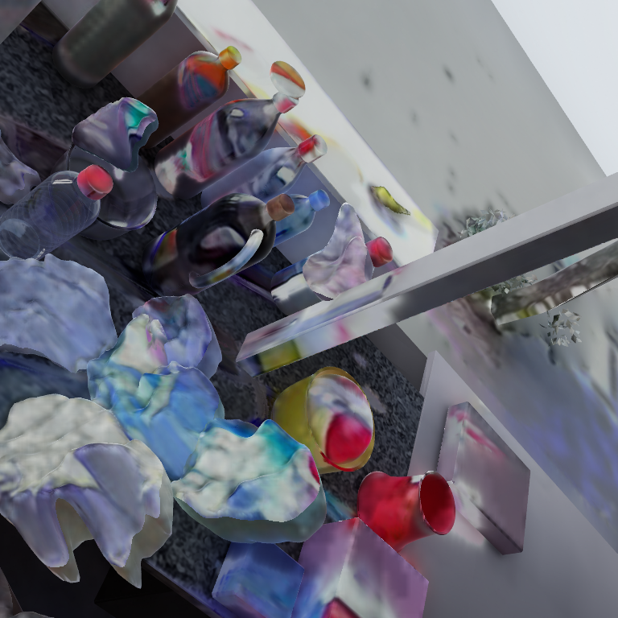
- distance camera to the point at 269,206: 1011 mm
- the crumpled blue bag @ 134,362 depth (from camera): 1013 mm
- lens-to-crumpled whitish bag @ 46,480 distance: 841 mm
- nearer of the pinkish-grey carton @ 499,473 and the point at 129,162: the point at 129,162
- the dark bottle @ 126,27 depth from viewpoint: 1044 mm
